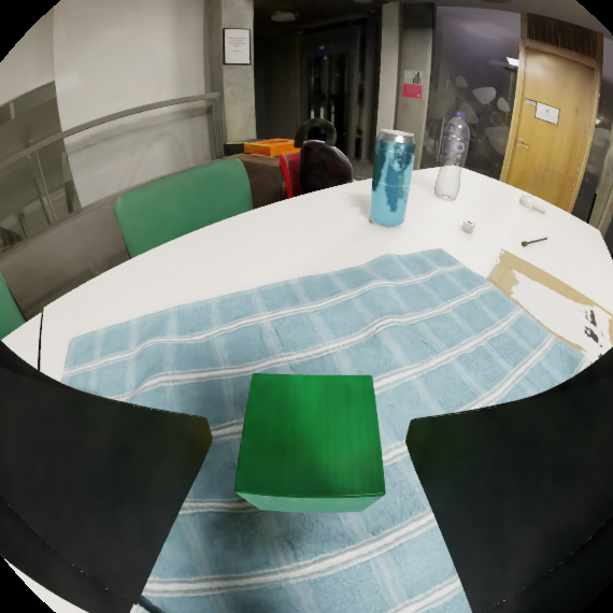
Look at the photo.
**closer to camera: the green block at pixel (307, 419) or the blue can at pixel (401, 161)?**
the green block

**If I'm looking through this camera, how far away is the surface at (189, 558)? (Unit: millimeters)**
110 mm

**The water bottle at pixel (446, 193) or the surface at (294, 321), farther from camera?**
the water bottle at pixel (446, 193)

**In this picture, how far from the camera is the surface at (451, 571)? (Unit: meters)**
0.099 m

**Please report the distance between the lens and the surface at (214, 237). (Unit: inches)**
17.2 in

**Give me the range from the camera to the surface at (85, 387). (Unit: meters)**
0.208 m

